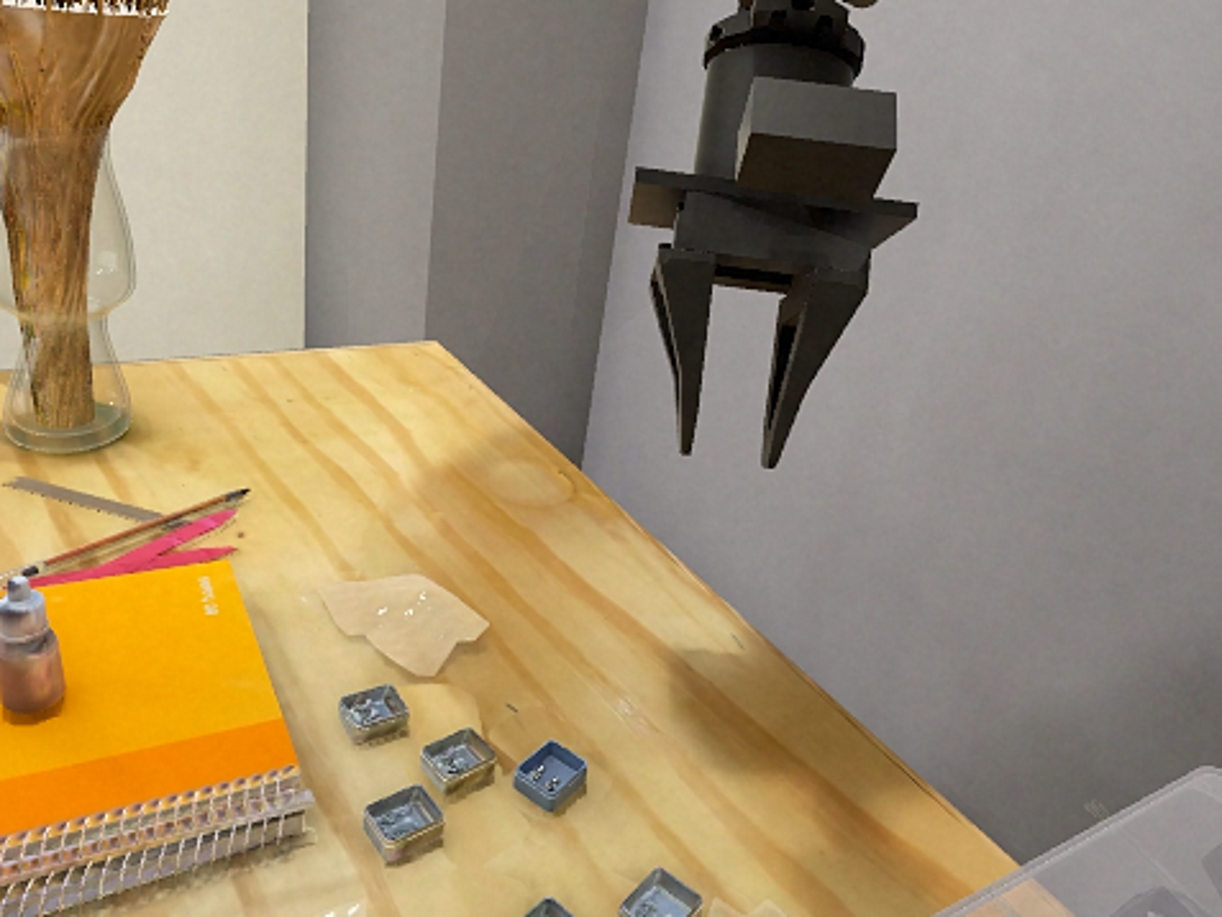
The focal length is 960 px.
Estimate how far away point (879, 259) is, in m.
1.587
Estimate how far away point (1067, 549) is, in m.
1.345
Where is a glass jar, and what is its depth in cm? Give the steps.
Location: (70, 393)
Endpoints: (49, 128), (49, 450)
Apparent span = 450 − 128 = 322 px
True span ≈ 18.8 cm
Distance = focal length × true span ÷ apparent span = 960 × 18.8 ÷ 322 = 56.0 cm
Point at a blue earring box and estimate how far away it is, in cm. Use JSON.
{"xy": [534, 774], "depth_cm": 38.5}
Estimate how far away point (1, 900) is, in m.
0.300
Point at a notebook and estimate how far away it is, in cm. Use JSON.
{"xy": [85, 884], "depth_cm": 31.1}
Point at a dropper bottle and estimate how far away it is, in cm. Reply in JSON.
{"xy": [42, 669], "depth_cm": 35.1}
